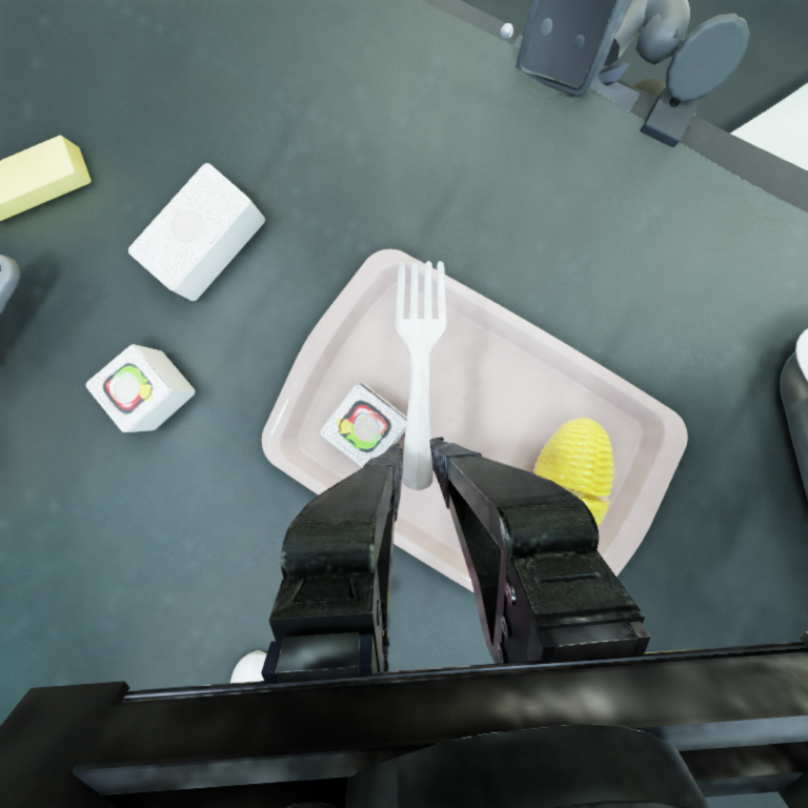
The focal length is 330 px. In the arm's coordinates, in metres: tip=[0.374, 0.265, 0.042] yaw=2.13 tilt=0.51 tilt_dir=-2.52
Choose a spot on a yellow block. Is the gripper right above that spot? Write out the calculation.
Yellow block: at (21, 188)
Spot straight below the gripper: (415, 438)
Error right in the picture ≈ -0.236 m
Error up in the picture ≈ 0.170 m
Picture right, in the arm's axes = (cos(yaw), sin(yaw)) = (cos(2.13), sin(2.13)) = (-0.531, 0.848)
Picture up, in the arm's axes = (-sin(yaw), cos(yaw)) = (-0.848, -0.531)
Move = error right × picture right + error up × picture up = -0.236 × (-0.531, 0.848) + 0.170 × (-0.848, -0.531) = (-0.019, -0.290) m
Goal = tip + move = (0.374, 0.265) + (-0.019, -0.290) = (0.355, -0.025) m
Distance to move = √((-0.019)² + (-0.290)²) = 0.291 m
Lined up (within 0.02 m)? 0.291 ≥ 0.02, so no
